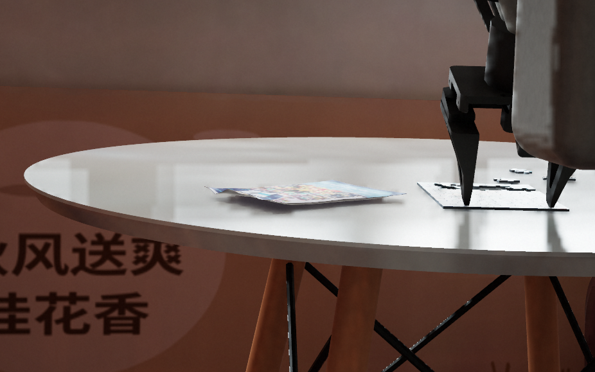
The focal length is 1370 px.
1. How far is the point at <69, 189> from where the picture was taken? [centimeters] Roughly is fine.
111
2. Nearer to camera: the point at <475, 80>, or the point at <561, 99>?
point at <561, 99>
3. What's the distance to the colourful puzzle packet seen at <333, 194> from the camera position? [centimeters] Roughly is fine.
108
